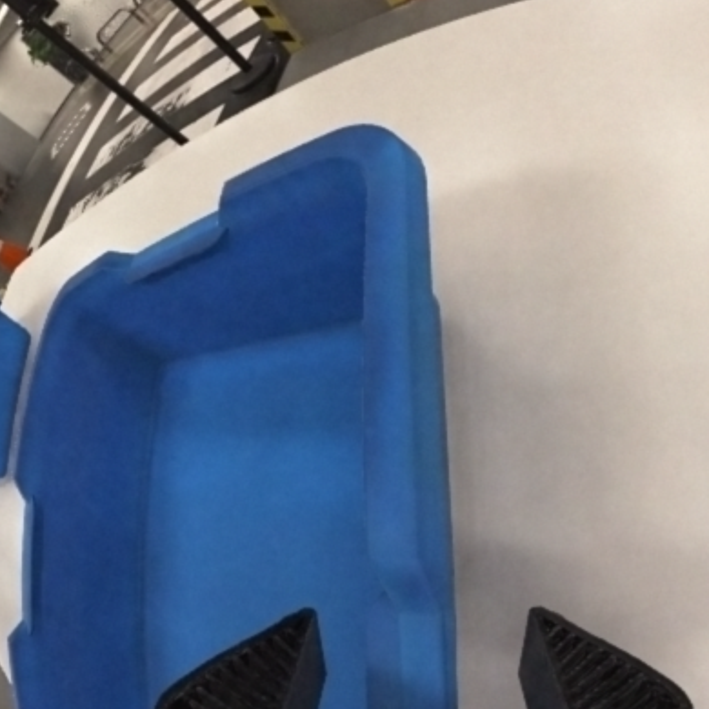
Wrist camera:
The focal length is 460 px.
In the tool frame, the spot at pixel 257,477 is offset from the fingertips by 7.3 centimetres left, 0.3 centimetres up and 8.9 centimetres forward.
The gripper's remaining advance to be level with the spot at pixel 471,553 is 4.1 centimetres.
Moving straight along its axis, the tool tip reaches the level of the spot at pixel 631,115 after 9.2 centimetres.
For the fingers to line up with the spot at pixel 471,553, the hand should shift 1.7 centimetres right.
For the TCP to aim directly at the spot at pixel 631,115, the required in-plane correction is 9.4 centimetres right and 16.5 centimetres up.
